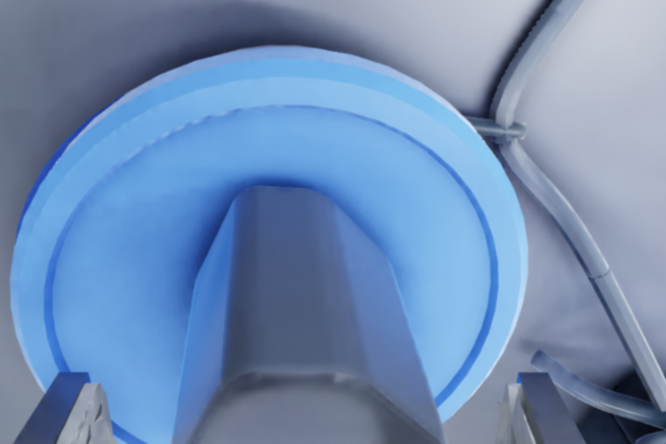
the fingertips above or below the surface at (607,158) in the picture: below
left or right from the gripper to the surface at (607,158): right
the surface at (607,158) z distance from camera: 14 cm
